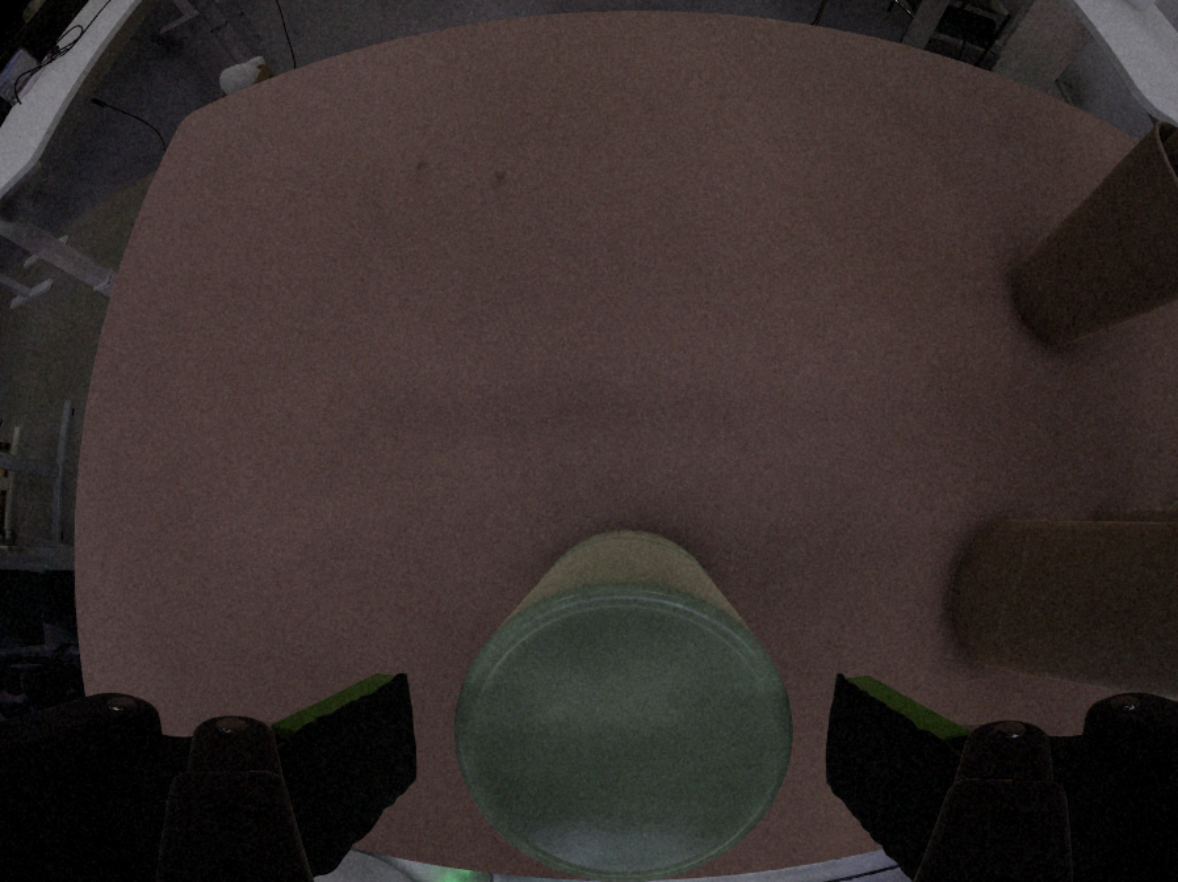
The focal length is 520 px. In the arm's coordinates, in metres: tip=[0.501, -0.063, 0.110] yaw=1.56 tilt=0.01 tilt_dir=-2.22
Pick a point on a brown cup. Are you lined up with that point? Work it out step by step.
Brown cup: at (1127, 592)
Where the gripper would land: (625, 618)
Gap right in the picture ≈ 0.188 m
Gap up in the picture ≈ 0.010 m
Picture right, in the arm's axes = (cos(yaw), sin(yaw)) = (cos(1.56), sin(1.56)) = (0.011, 1.000)
Picture up, in the arm's axes = (-sin(yaw), cos(yaw)) = (-1.000, 0.011)
Move = gap right · picture right + gap up · picture up = 0.188 · (0.011, 1.000) + 0.010 · (-1.000, 0.011) = (-0.008, 0.188) m
New position = tip + move = (0.501, -0.063) + (-0.008, 0.188) = (0.493, 0.125) m
Length of the move = √((-0.008)² + 0.188²) = 0.188 m
Lined up (within 0.02 m)? 0.188 ≥ 0.02, so no
